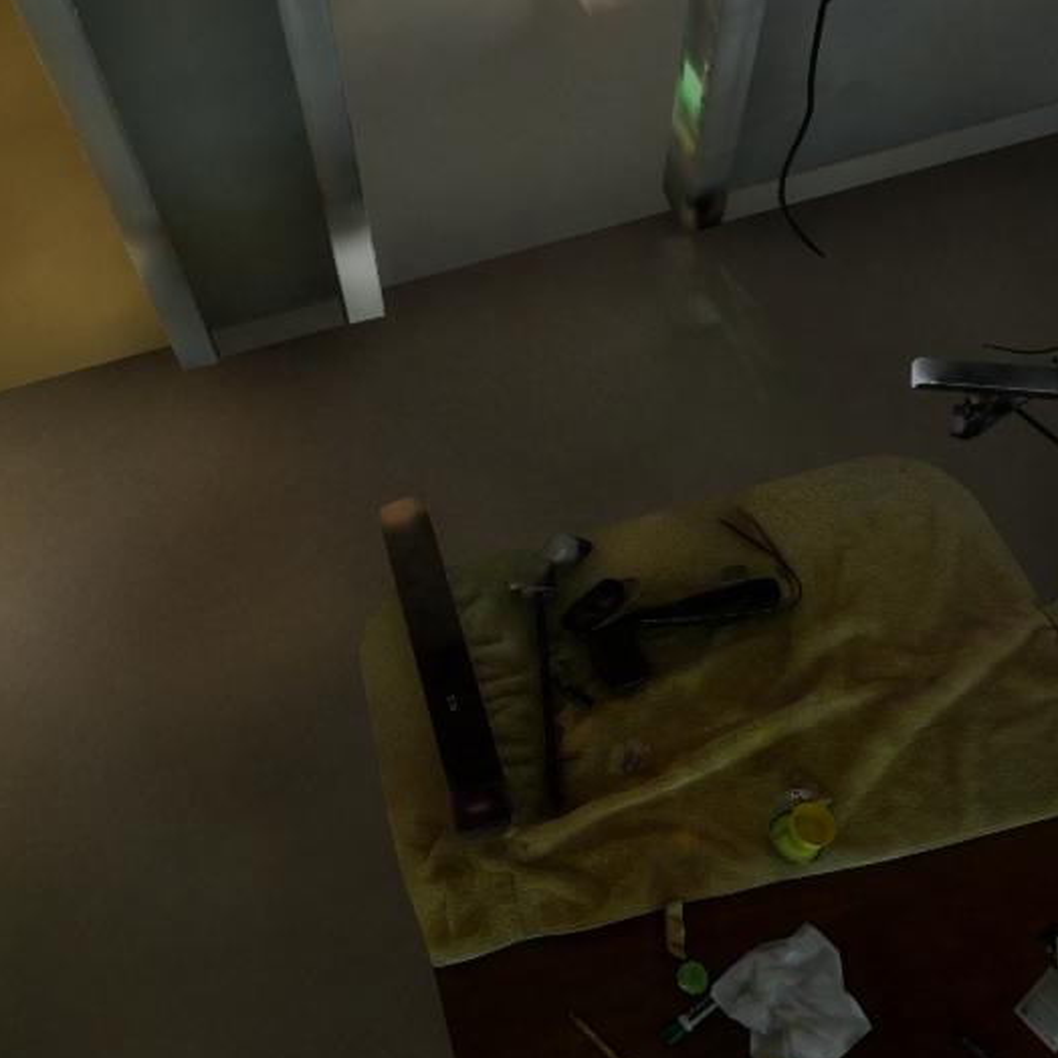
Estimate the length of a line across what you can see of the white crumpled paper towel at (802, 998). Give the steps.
True size ≈ 14.5 cm
Edge pixels: (751, 1033), (841, 973)
Size in the image = √((841 - 751)² + (1033 - 973)²) = 108 px
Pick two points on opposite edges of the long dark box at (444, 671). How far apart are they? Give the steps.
True size ≈ 54.7 cm
Edge pixels: (399, 500), (488, 833)
Size in the image = √((488 - 399)² + (833 - 500)²) = 345 px
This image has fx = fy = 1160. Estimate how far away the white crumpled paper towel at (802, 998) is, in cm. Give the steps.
Distance = focal length · true size / size in the image = 1160 · 14.5 / 108 = 155.7 cm
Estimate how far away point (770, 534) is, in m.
1.864
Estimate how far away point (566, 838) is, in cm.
166.8
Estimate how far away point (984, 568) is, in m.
1.793
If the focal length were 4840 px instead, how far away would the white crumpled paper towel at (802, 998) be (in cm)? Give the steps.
Distance = focal length · true size / size in the image = 4840 · 14.5 / 108 = 649.8 cm
